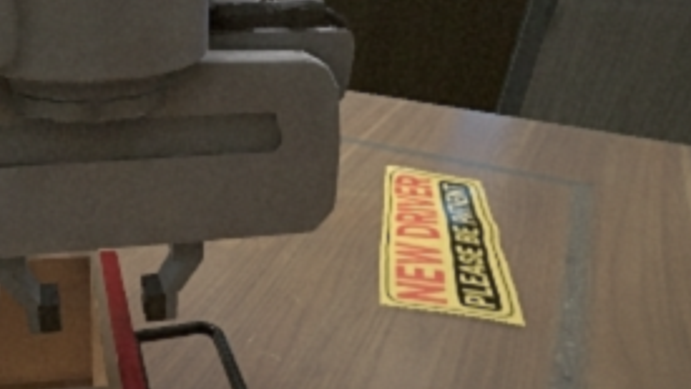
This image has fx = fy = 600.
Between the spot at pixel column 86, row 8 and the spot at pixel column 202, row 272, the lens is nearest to the spot at pixel column 86, row 8.
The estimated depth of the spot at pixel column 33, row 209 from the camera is 20.7 cm.
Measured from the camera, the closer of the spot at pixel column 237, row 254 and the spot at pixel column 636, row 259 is the spot at pixel column 237, row 254.
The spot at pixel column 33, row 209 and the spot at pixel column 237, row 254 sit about 30.9 cm from each other.
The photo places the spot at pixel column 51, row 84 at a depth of 18.4 cm.
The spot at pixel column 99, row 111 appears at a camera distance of 19.3 cm.
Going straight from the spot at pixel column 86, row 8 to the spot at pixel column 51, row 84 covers 3.1 cm.
